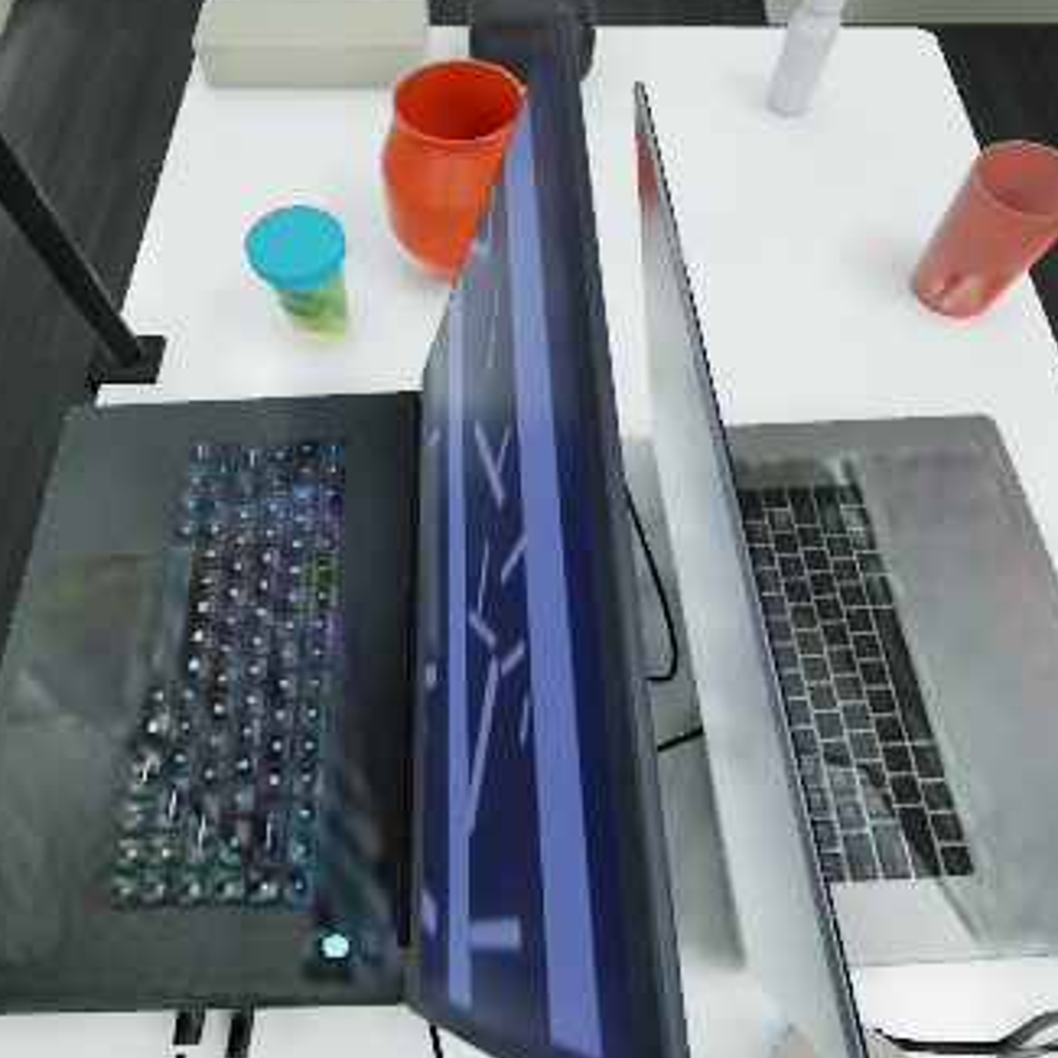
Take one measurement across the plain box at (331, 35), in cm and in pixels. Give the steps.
True size ≈ 22.1 cm
Edge pixels: (192, 35), (428, 35)
Size in the image = 428 − 192 = 236 px
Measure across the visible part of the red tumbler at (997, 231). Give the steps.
True size ≈ 7.7 cm
Edge pixels: (954, 192), (1031, 263)
Size in the image = √((1031 − 954)² + (263 − 192)²) = 105 px
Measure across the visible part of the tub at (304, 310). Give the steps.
True size ≈ 5.3 cm
Edge pixels: (280, 315), (347, 298)
Size in the image = √((347 − 280)² + (315 − 298)²) = 69 px
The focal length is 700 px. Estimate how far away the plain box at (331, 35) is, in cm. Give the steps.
Distance = focal length × true size ÷ size in the image = 700 × 22.1 ÷ 236 = 65.6 cm
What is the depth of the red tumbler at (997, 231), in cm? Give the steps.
Distance = focal length × true size ÷ size in the image = 700 × 7.7 ÷ 105 = 51.3 cm
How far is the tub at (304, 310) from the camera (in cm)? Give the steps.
Distance = focal length × true size ÷ size in the image = 700 × 5.3 ÷ 69 = 53.8 cm
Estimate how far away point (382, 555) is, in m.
0.459
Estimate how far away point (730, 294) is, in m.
0.583
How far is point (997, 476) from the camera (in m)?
0.500
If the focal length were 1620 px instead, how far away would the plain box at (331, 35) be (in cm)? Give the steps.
Distance = focal length × true size ÷ size in the image = 1620 × 22.1 ÷ 236 = 151.7 cm
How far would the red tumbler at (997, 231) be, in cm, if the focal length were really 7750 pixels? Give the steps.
Distance = focal length × true size ÷ size in the image = 7750 × 7.7 ÷ 105 = 568.3 cm
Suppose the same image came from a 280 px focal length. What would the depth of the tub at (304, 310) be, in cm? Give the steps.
Distance = focal length × true size ÷ size in the image = 280 × 5.3 ÷ 69 = 21.5 cm
